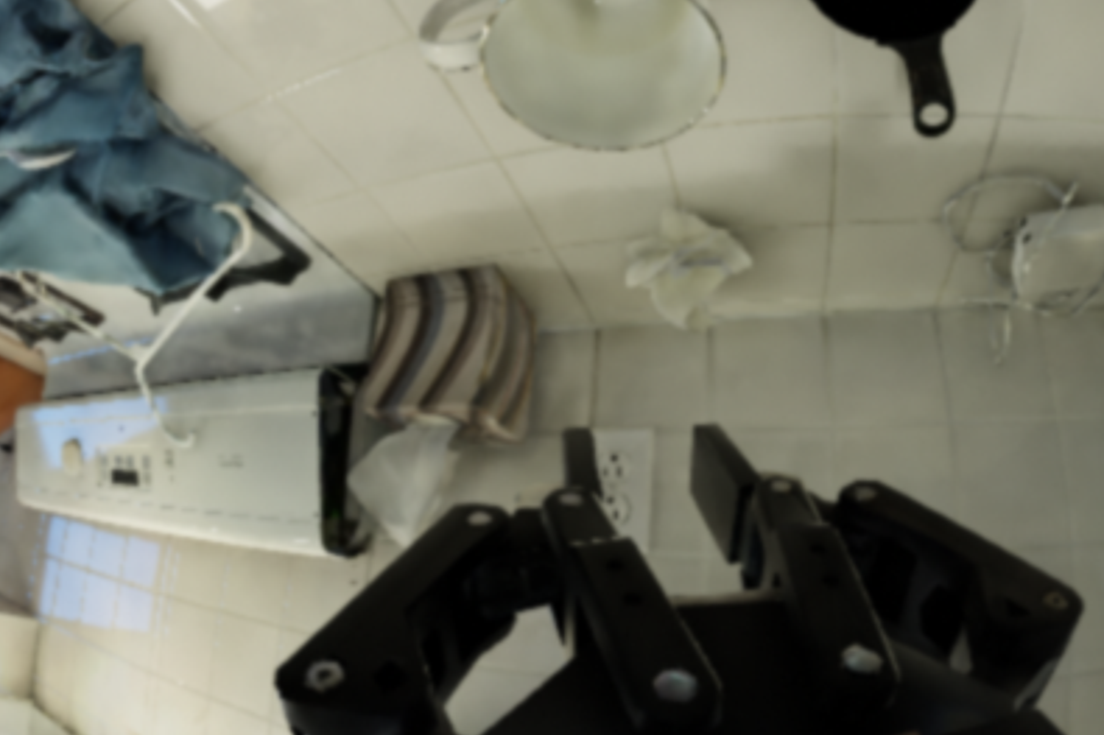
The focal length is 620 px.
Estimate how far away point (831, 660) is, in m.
0.068
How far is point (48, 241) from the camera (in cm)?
34.7
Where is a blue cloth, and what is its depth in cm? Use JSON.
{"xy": [88, 205], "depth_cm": 33.6}
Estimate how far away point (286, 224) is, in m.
0.509
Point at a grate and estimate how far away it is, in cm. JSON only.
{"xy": [57, 336], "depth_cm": 74.9}
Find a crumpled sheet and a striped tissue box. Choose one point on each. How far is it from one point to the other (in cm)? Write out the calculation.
Crumpled sheet: pixel (674, 275), depth ≈ 46.9 cm
Striped tissue box: pixel (465, 347), depth ≈ 49.8 cm
Offset across the image ≈ 17.5 cm
Depth offset = 49.8 - 46.9 = 2.9 cm
Straight-line distance = sqrt(offset across the image^2 + depth offset^2) = sqrt(17.5^2 + 2.9^2) = 17.7 cm
